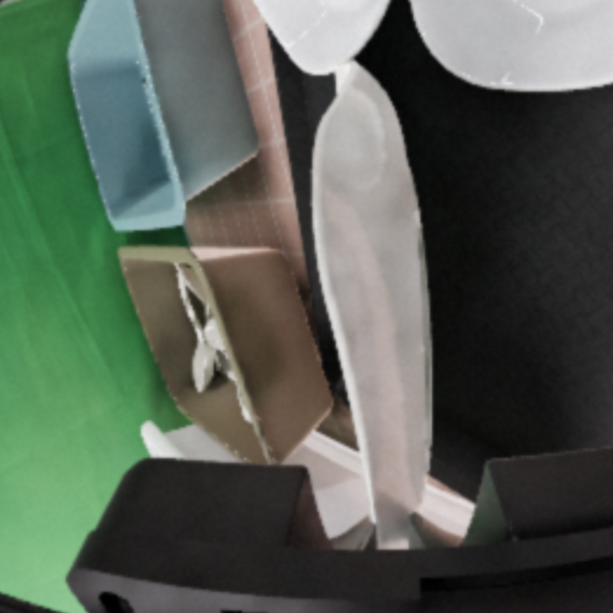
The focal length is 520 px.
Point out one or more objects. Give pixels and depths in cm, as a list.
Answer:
- blue bin [144,149]: 60.0 cm
- brown bin [266,311]: 43.2 cm
- white square plate [365,219]: 11.0 cm

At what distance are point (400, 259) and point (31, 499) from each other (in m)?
0.68

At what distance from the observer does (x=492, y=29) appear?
0.19 metres

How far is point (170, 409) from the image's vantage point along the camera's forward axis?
704 mm

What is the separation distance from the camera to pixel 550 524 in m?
0.04

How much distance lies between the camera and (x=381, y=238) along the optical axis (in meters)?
0.11

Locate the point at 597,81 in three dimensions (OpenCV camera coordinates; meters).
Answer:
(0.101, -0.078, 0.149)

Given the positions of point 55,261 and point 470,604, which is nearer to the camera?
point 470,604

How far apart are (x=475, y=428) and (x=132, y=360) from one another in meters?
0.48

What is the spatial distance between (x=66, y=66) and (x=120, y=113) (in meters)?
0.10

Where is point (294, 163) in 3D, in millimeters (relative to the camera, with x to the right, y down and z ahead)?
(-9, -102, 361)

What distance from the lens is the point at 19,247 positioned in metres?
0.56

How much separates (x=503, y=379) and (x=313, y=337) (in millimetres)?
216

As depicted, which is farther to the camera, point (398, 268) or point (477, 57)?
point (477, 57)

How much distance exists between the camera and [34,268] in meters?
0.58

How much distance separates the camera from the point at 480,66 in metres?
0.19

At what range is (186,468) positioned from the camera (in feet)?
0.17

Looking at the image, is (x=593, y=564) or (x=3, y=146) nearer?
(x=593, y=564)
